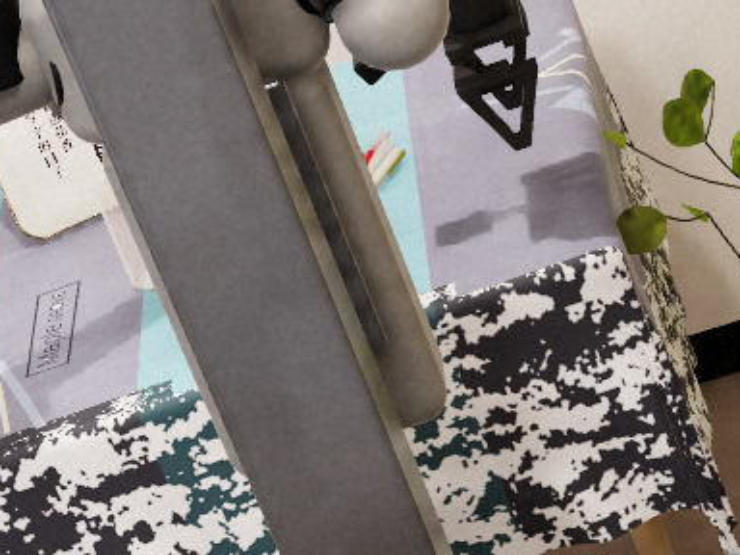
The surface at (336, 162) and the surface at (581, 386) differ in depth, and the closer of them is the surface at (336, 162).
The distance from the surface at (428, 39) to the surface at (629, 243) is 0.47 metres.
Relative to the camera, the surface at (428, 39) sits at a depth of 2.14 metres.
The surface at (629, 243) sits deeper in the scene than the surface at (49, 27), by 0.40 metres.
The depth of the surface at (588, 523) is 2.60 metres.
